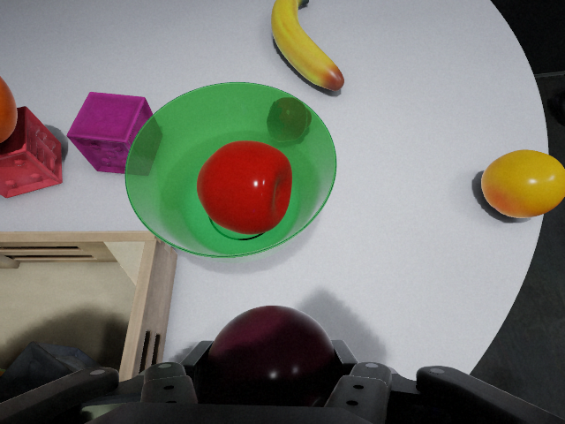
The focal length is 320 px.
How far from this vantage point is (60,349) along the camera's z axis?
0.225 metres

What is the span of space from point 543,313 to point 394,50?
1.011 m

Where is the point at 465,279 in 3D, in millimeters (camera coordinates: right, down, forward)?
(159, 58, 280)

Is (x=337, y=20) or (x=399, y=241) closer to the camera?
(x=399, y=241)

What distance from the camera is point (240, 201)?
9.38 inches

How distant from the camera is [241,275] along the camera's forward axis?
11.05 inches

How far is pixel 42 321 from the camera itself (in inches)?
10.14

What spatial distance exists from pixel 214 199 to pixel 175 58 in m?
0.255

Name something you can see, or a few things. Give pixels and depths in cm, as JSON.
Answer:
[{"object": "yellow banana", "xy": [298, 52], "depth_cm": 36.5}, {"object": "yellow peach", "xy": [525, 181], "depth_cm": 26.6}, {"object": "red apple", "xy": [246, 205], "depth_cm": 23.8}]

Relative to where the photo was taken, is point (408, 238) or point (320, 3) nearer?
point (408, 238)

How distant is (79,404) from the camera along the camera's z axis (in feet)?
0.297

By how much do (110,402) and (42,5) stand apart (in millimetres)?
574

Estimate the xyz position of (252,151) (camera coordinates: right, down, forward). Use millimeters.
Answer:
(-23, -46, 248)

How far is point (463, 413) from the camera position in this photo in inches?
3.74

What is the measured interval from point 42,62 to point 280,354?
18.73 inches

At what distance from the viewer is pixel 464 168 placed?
0.332m

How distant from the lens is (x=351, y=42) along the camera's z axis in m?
0.419

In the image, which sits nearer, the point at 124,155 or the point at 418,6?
the point at 124,155
